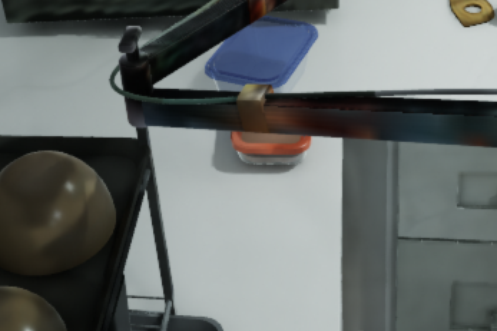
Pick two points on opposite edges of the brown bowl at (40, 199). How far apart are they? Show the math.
Physical size ≈ 9.9 cm
Edge pixels: (48, 150), (48, 275)
Size in the image = 275 − 150 = 125 px
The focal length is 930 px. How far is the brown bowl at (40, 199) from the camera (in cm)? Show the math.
Depth = focal length × physical size / size in the image = 930 × 9.9 / 125 = 73.7 cm
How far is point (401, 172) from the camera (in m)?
1.291
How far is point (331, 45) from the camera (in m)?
1.365
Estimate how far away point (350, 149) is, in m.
1.309
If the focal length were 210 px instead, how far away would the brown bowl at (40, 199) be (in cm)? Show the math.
Depth = focal length × physical size / size in the image = 210 × 9.9 / 125 = 16.6 cm
